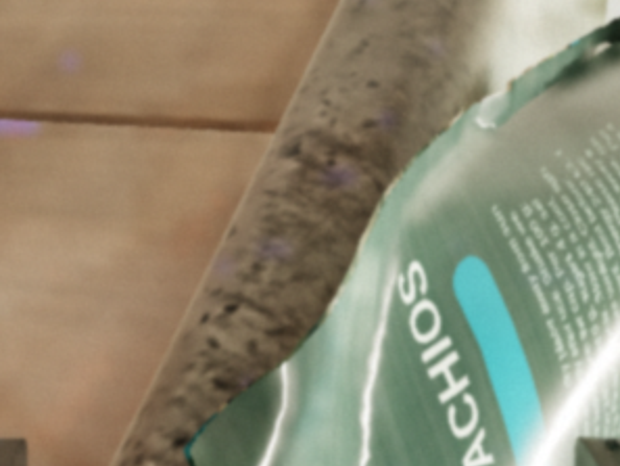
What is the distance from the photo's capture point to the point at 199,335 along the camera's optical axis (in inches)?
9.87

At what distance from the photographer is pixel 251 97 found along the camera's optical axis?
35.5 centimetres

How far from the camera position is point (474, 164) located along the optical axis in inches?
9.55

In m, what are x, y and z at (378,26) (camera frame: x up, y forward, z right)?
(0.043, 0.309, 0.014)

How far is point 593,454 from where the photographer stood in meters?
0.174

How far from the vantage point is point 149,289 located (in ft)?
1.018

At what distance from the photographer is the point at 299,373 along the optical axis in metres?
0.175

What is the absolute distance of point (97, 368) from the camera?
296mm

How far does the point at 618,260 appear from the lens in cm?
26.1

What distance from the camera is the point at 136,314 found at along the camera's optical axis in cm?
30.5

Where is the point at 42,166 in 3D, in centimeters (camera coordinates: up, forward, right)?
(1.6, 34.9, -6.3)
